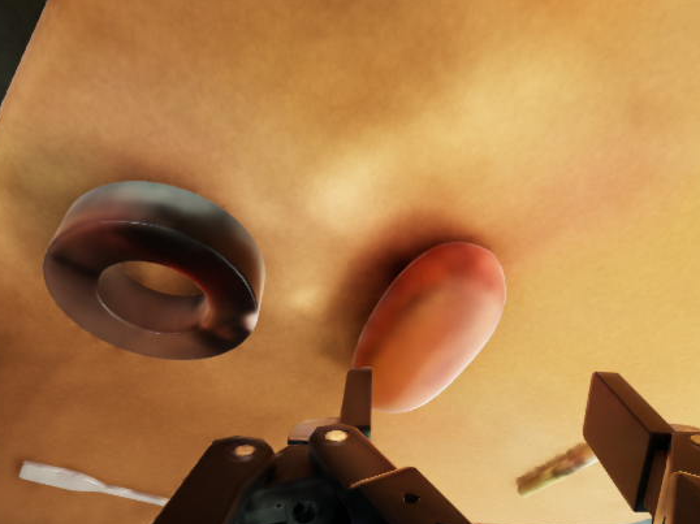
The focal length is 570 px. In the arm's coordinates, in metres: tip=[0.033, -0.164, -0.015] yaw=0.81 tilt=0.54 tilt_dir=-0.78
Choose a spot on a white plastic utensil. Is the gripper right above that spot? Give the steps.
White plastic utensil: pixel (39, 472)
Where the gripper would land: (469, 329)
Gap right in the picture: about -0.218 m
Gap up in the picture: about -0.161 m
Picture right, in the arm's axes = (cos(yaw), sin(yaw)) = (cos(0.81), sin(0.81)) = (0.689, 0.724)
Picture up, in the arm's axes = (-sin(yaw), cos(yaw)) = (-0.724, 0.689)
Move = gap right * picture right + gap up * picture up = -0.218 * (0.689, 0.724) + (-0.161) * (-0.724, 0.689) = (-0.034, -0.269) m
Target = tip + move = (0.033, -0.164) + (-0.034, -0.269) = (-0.001, -0.433) m
Distance to move = sqrt((-0.034)^2 + (-0.269)^2) = 0.271 m
Lined up (within 0.02 m)? 0.271 >= 0.02, so no
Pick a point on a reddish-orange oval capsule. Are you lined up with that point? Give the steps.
Reddish-orange oval capsule: pixel (453, 303)
Where the gripper would land: (469, 329)
Gap right in the picture: about -0.007 m
Gap up in the picture: about 0.011 m
Picture right, in the arm's axes = (cos(yaw), sin(yaw)) = (cos(0.81), sin(0.81)) = (0.689, 0.724)
Picture up, in the arm's axes = (-sin(yaw), cos(yaw)) = (-0.724, 0.689)
Move = gap right * picture right + gap up * picture up = -0.007 * (0.689, 0.724) + 0.011 * (-0.724, 0.689) = (-0.013, 0.003) m
Target = tip + move = (0.033, -0.164) + (-0.013, 0.003) = (0.020, -0.161) m
Distance to move = sqrt((-0.013)^2 + 0.003^2) = 0.013 m
Lined up (within 0.02 m)? 0.013 < 0.02, so yes
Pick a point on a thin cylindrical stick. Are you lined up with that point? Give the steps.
Thin cylindrical stick: pixel (541, 480)
Where the gripper would land: (469, 329)
Gap right in the picture: about 0.062 m
Gap up in the picture: about -0.147 m
Picture right, in the arm's axes = (cos(yaw), sin(yaw)) = (cos(0.81), sin(0.81)) = (0.689, 0.724)
Picture up, in the arm's axes = (-sin(yaw), cos(yaw)) = (-0.724, 0.689)
Move = gap right * picture right + gap up * picture up = 0.062 * (0.689, 0.724) + (-0.147) * (-0.724, 0.689) = (0.149, -0.056) m
Target = tip + move = (0.033, -0.164) + (0.149, -0.056) = (0.182, -0.220) m
Distance to move = sqrt(0.149^2 + (-0.056)^2) = 0.159 m
Lined up (within 0.02 m)? 0.159 >= 0.02, so no
